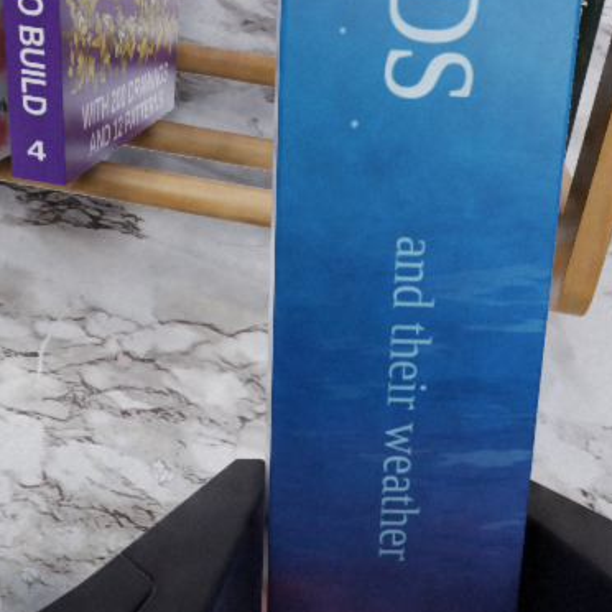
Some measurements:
(1) Could you estimate how far pixel [247, 380] is from the camera in millimeters? Leave out the unit.
Solution: 376
(2) I want to know how far pixel [321, 310] is from the camera. (in millimeters) Leave out the unit.
Solution: 73
(3) Please tell me the depth of pixel [385, 370] as seen from the camera. (in millimeters) Leave out the unit.
Solution: 75
(4) From where this photo was taken, how far away is pixel [27, 435] in millimeters? Leave out the unit.
Solution: 371
(5) distance camera pixel [260, 461]
(in millimeters) Leave out the unit.
Solution: 105
